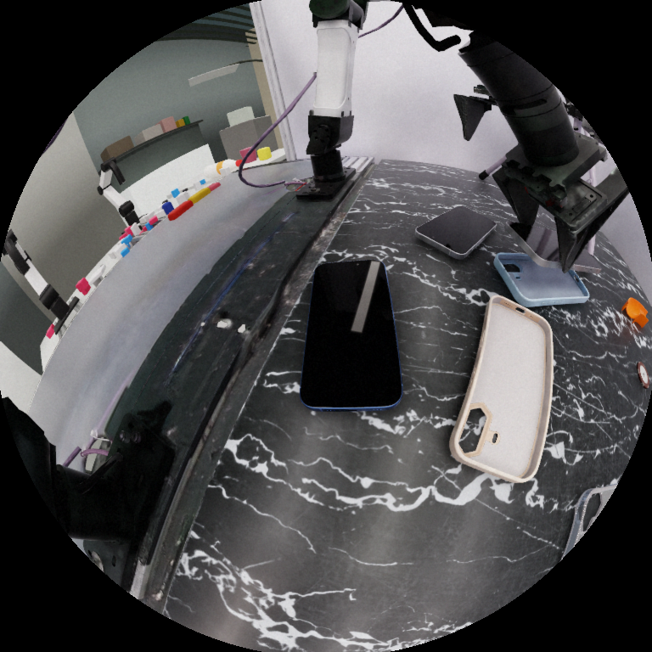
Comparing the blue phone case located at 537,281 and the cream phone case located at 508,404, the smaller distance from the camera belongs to the cream phone case.
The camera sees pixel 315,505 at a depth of 112mm.
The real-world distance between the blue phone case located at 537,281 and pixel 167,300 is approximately 471mm.
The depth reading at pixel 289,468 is 129mm.
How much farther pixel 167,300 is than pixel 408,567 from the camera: 184mm.
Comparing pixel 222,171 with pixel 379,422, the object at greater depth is pixel 222,171.
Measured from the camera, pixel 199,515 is 108mm away.
